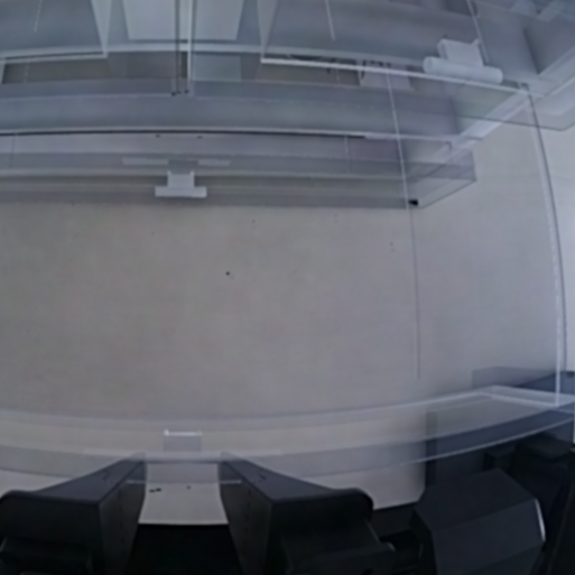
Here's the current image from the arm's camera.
depth at the white drawer cabinet @ (x=137, y=238) = 19.2 cm
the white drawer cabinet @ (x=137, y=238) to the spot at pixel (x=407, y=553) dist = 31.2 cm
nearer the camera, the spot at pixel (x=175, y=553) or the spot at pixel (x=271, y=557) = the spot at pixel (x=271, y=557)
